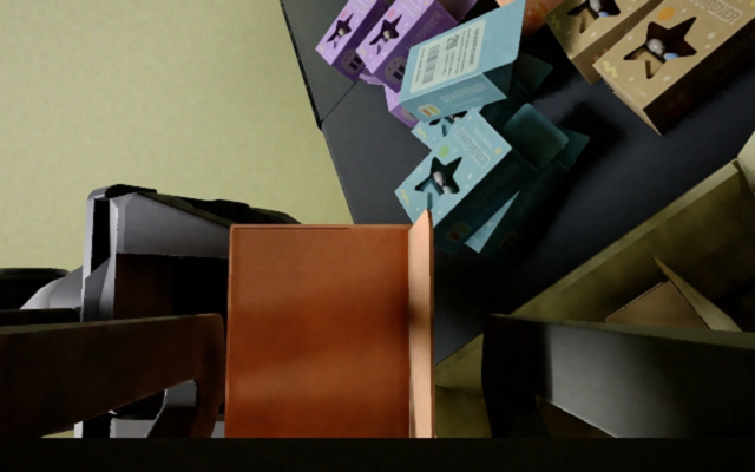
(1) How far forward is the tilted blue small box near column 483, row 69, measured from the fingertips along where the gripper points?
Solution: I'd say 26.0 cm.
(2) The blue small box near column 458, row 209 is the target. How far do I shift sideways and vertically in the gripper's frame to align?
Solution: Go 5.3 cm right and 1.7 cm down.
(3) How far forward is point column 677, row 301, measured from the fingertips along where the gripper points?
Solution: I'd say 8.8 cm.
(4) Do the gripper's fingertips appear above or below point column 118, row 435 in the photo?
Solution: In the photo, the gripper's fingertips are above point column 118, row 435.
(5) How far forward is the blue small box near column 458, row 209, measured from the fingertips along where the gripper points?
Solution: I'd say 21.5 cm.
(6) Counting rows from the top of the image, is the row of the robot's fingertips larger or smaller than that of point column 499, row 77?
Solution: The row number is larger for the robot's fingertips.
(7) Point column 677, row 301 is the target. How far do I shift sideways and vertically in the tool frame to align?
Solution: It's 11.5 cm right and 2.6 cm down.
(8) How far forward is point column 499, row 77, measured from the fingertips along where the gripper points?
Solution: I'd say 27.5 cm.
